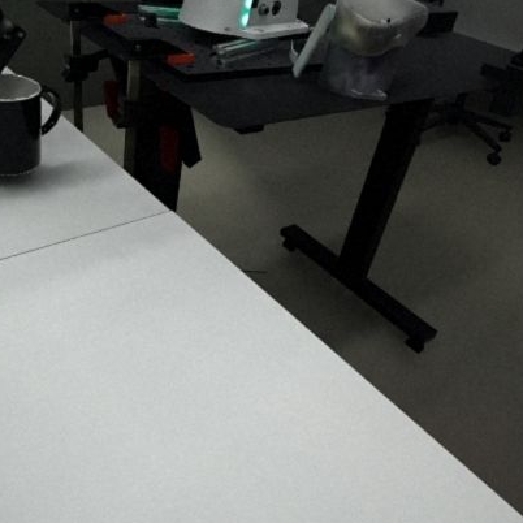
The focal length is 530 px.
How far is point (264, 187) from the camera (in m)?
2.226
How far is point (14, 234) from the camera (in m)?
0.566
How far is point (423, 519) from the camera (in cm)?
35.9
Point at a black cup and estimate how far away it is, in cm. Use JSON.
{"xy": [16, 111], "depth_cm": 58.1}
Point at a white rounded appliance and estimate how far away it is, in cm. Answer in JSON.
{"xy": [357, 34], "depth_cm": 70.0}
